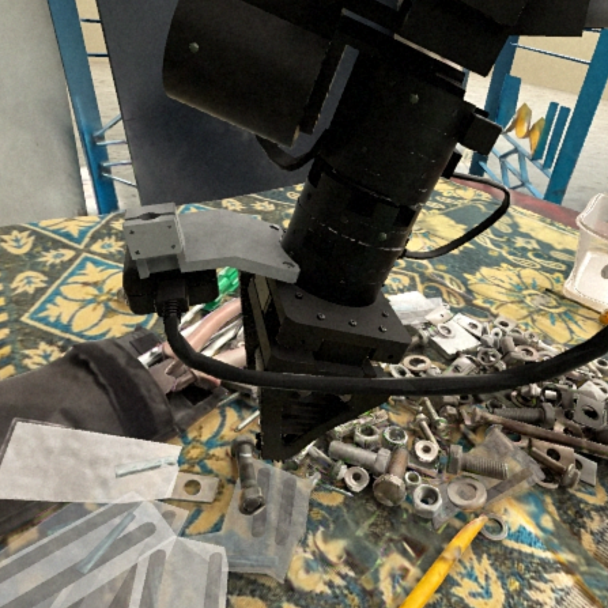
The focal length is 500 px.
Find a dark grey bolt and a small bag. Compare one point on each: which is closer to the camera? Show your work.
Dark grey bolt: pixel (248, 491), depth ≈ 28.7 cm
Small bag: pixel (176, 590), depth ≈ 25.2 cm
Comparison: 25.2 < 28.7
Answer: small bag
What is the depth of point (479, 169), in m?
1.725
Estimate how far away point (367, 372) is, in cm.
23.2
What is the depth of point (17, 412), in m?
0.305
